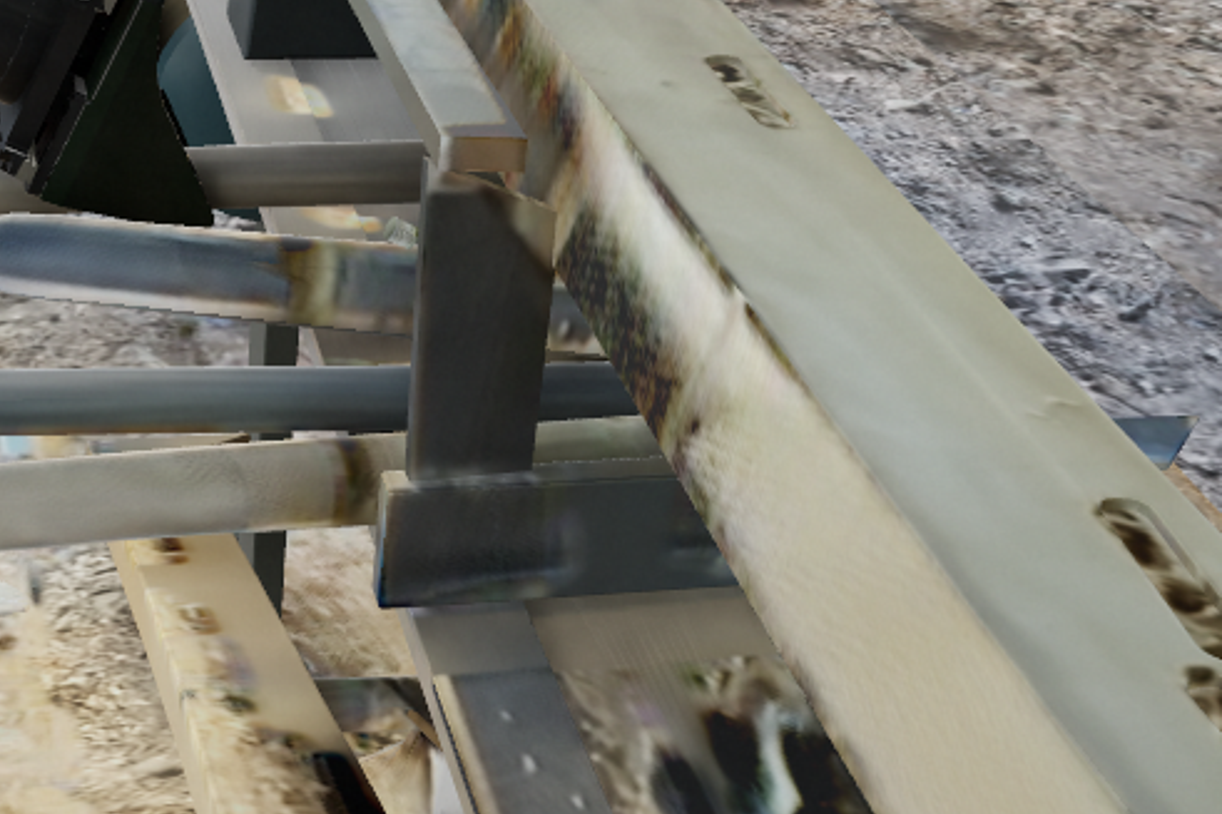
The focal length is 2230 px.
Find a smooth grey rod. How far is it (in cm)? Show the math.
Pixel: (140, 409)
Edges: (166, 368), (167, 432)
Size in the image = √((167 - 166)² + (432 - 368)²) = 64 px
Actual size ≈ 2.5 cm
Distance = focal length × actual size / size in the image = 2230 × 2.5 / 64 = 87.1 cm
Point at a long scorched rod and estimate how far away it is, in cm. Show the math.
Pixel: (207, 481)
Edges: (64, 458), (71, 544)
Size in the image = √((71 - 64)² + (544 - 458)²) = 86 px
Actual size ≈ 3.0 cm
Distance = focal length × actual size / size in the image = 2230 × 3.0 / 86 = 77.8 cm
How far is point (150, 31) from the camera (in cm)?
91.0
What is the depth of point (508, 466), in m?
0.759
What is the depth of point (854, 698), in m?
0.505
